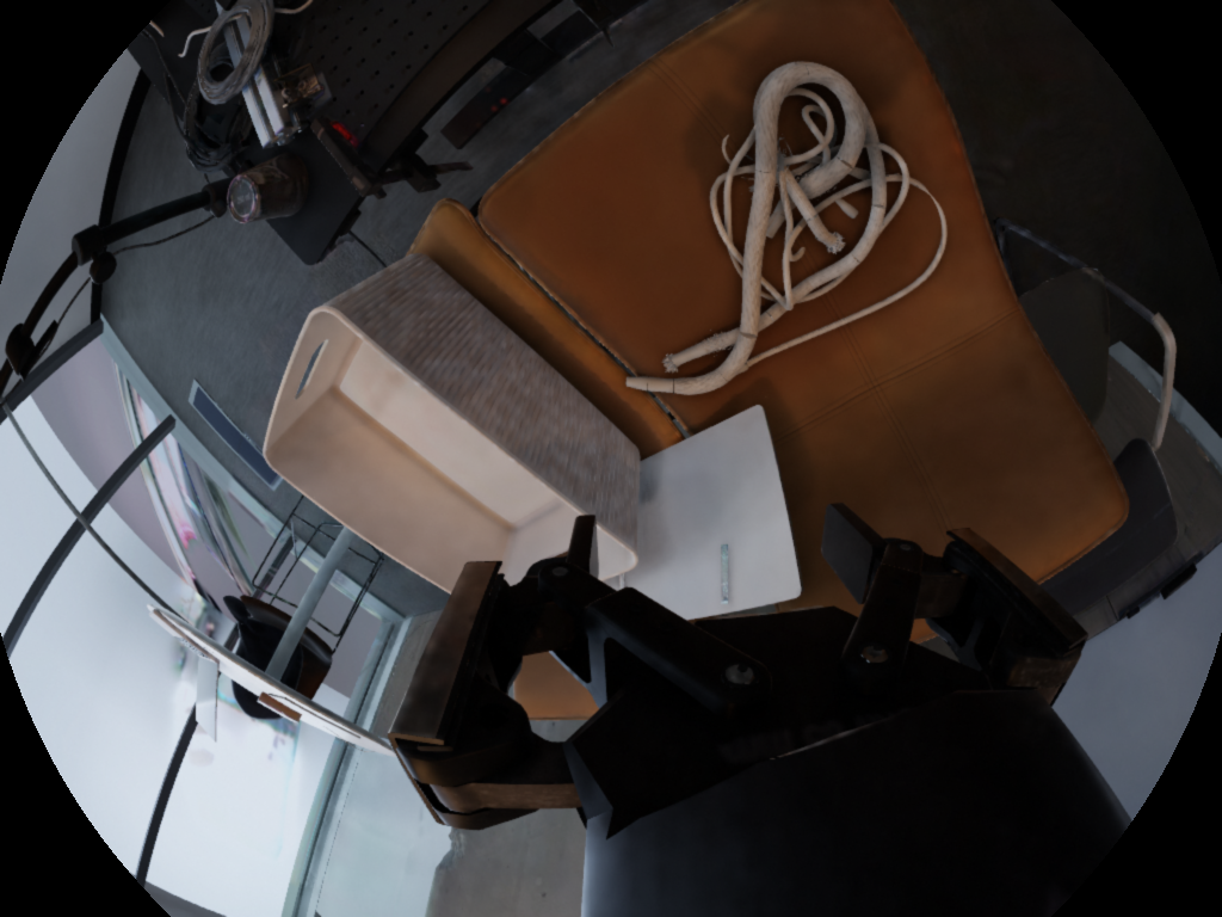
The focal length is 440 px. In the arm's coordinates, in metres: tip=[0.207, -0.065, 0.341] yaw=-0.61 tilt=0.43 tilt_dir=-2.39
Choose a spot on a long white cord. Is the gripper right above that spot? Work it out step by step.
Long white cord: at (779, 348)
Spot straight below the gripper: (685, 278)
Error right in the picture ~ 0.106 m
Error up in the picture ~ -0.075 m
Picture right, in the arm's axes = (cos(yaw), sin(yaw)) = (cos(-0.61), sin(-0.61)) = (0.820, -0.573)
Picture up, in the arm's axes = (-sin(yaw), cos(yaw)) = (0.573, 0.820)
Move = error right * picture right + error up * picture up = 0.106 * (0.820, -0.573) + (-0.075) * (0.573, 0.820) = (0.044, -0.122) m
New position = tip + move = (0.207, -0.065) + (0.044, -0.122) = (0.251, -0.187) m
Length of the move = sqrt(0.044**2 + (-0.122)**2) = 0.130 m
Lined up (within 0.02 m)? 0.130 >= 0.02, so no
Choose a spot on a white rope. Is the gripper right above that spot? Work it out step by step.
White rope: at (878, 165)
Spot straight below the gripper: (685, 278)
Error right in the picture ~ 0.178 m
Error up in the picture ~ 0.137 m
Picture right, in the arm's axes = (cos(yaw), sin(yaw)) = (cos(-0.61), sin(-0.61)) = (0.820, -0.573)
Picture up, in the arm's axes = (-sin(yaw), cos(yaw)) = (0.573, 0.820)
Move = error right * picture right + error up * picture up = 0.178 * (0.820, -0.573) + 0.137 * (0.573, 0.820) = (0.224, 0.010) m
New position = tip + move = (0.207, -0.065) + (0.224, 0.010) = (0.431, -0.055) m
Length of the move = sqrt(0.224**2 + 0.010**2) = 0.224 m
Lined up (within 0.02 m)? 0.224 >= 0.02, so no
